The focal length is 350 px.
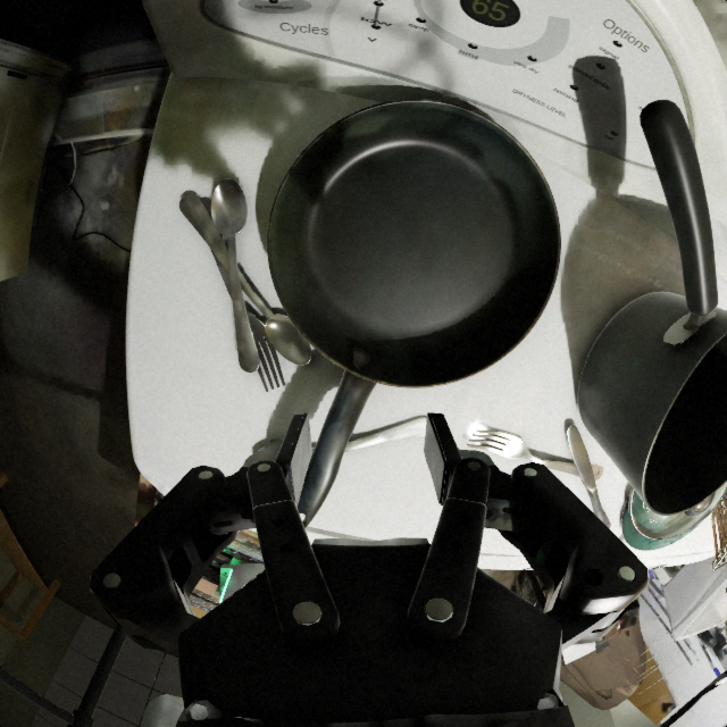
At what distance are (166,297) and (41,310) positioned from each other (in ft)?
5.585

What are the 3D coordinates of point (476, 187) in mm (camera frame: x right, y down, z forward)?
(85, -131, 233)

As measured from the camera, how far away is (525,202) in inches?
8.82

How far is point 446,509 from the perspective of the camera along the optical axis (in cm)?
8.3

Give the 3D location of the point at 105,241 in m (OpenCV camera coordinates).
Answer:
(-1.045, -0.494, 1.104)

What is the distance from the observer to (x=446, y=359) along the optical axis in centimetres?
26.9

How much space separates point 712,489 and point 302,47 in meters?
0.512

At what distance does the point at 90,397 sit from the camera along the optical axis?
1.376 metres

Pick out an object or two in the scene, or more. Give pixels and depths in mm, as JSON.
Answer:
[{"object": "spoon", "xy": [223, 214], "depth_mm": 244}, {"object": "table knife", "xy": [586, 470], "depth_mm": 326}, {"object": "black frying pan", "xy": [426, 252], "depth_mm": 254}, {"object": "fork", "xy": [257, 331], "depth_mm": 279}, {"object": "black saucepan", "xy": [682, 349], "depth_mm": 177}]

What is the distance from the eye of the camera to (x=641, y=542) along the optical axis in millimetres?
360

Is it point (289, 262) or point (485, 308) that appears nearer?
point (289, 262)

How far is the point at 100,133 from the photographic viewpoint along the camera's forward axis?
2.648 feet

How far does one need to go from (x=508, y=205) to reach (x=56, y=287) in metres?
1.806

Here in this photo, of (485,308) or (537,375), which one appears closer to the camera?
(485,308)

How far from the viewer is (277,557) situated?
2.71 inches

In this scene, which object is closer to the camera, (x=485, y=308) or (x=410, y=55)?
(x=410, y=55)

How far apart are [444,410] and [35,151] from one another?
1.574 meters

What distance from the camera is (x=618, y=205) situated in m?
0.231
